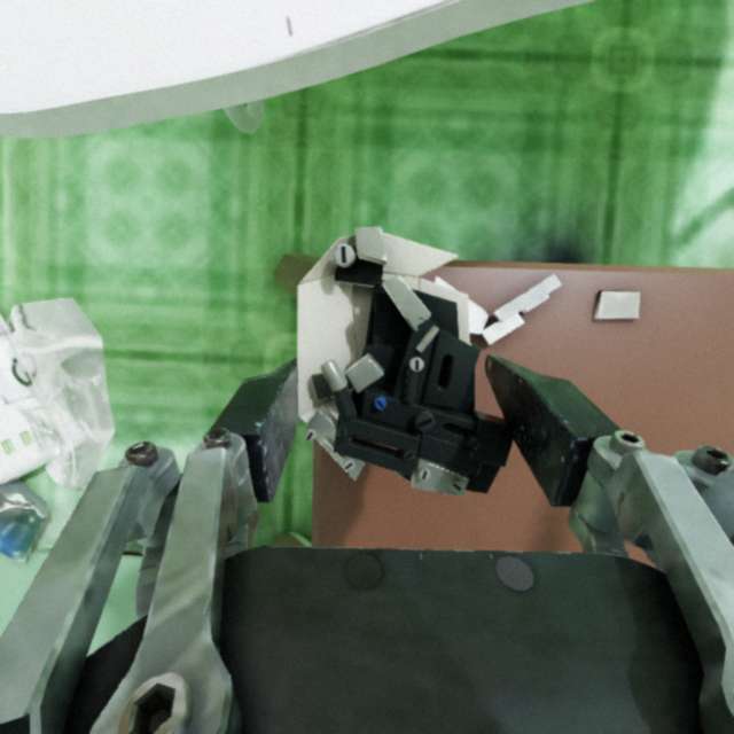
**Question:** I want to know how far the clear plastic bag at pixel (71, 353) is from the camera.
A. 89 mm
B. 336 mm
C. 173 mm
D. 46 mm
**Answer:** B.

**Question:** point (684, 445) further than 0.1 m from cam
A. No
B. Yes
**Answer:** B.

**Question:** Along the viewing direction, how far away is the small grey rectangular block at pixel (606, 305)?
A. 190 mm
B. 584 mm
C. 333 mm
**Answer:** A.

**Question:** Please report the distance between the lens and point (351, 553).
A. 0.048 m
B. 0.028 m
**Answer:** A.

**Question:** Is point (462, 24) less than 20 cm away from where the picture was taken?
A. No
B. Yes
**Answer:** B.

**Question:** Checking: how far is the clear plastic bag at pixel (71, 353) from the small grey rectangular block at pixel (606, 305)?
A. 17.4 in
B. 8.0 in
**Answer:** A.

